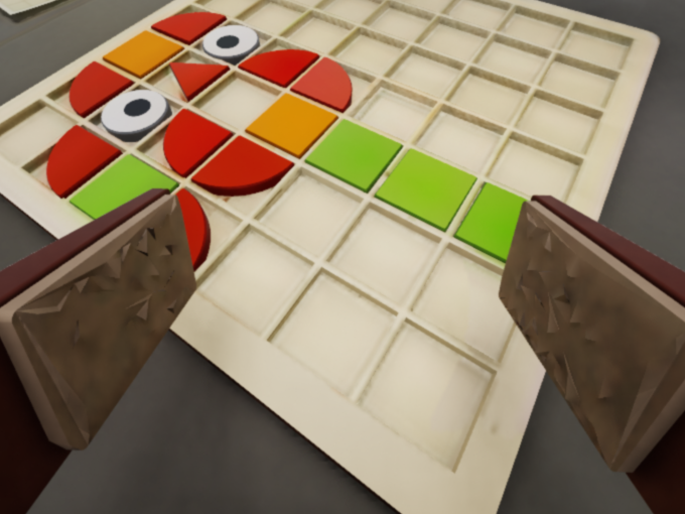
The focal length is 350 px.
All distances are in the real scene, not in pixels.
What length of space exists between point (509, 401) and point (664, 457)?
0.164 ft

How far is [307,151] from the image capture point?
0.13 meters

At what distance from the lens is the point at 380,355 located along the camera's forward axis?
93mm

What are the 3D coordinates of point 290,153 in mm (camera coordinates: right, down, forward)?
(-19, -37, 127)

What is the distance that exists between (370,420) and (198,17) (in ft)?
0.64

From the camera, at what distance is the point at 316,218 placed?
0.12 meters

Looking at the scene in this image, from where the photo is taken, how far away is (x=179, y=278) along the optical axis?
70 mm

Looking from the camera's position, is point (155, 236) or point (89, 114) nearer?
point (155, 236)

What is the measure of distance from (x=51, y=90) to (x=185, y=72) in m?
0.06

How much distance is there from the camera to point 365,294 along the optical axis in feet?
0.34

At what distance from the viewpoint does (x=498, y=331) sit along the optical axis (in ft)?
0.33

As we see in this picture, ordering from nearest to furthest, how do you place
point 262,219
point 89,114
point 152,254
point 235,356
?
point 152,254 → point 235,356 → point 262,219 → point 89,114

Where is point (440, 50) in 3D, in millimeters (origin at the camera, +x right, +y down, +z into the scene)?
(46, -96, 164)

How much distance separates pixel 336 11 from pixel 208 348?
0.18m

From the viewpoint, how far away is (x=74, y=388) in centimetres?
4.3

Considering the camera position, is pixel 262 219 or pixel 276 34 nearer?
pixel 262 219

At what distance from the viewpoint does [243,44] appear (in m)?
0.16
